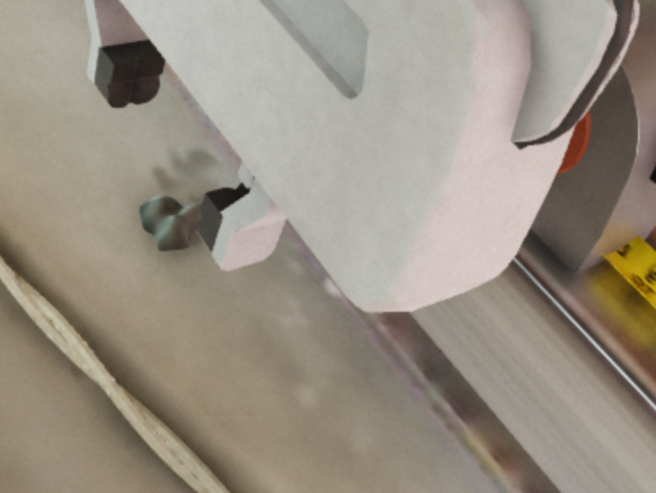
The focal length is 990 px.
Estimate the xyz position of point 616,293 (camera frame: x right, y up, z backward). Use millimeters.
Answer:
(74, -12, -261)

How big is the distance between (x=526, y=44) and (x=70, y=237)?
0.18 metres

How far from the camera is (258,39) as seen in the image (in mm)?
206

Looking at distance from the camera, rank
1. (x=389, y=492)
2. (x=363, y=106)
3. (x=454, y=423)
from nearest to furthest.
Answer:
(x=363, y=106) → (x=389, y=492) → (x=454, y=423)

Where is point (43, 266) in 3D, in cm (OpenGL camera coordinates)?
(-8.7, -0.6, -29.9)

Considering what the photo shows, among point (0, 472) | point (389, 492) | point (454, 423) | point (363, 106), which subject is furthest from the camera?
point (454, 423)

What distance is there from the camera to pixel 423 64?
0.555 feet

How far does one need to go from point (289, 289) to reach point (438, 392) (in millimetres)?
56

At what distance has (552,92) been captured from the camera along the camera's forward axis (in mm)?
167

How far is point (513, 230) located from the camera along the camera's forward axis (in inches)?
7.90

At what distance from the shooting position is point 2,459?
25.5 cm

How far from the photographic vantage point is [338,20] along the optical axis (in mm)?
188

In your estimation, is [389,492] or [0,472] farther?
[389,492]

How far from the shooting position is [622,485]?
0.26 m

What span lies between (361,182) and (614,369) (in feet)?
0.31

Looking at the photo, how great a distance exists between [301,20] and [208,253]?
13.4cm

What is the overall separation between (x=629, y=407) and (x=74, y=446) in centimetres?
14.3

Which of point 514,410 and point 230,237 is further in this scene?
point 514,410

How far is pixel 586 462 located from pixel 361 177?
118 mm

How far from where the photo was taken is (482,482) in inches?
11.30

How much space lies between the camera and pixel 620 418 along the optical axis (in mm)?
249

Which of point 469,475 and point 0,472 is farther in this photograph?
point 469,475

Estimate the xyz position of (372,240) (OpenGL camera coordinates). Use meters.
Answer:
(0.009, 0.001, -0.193)
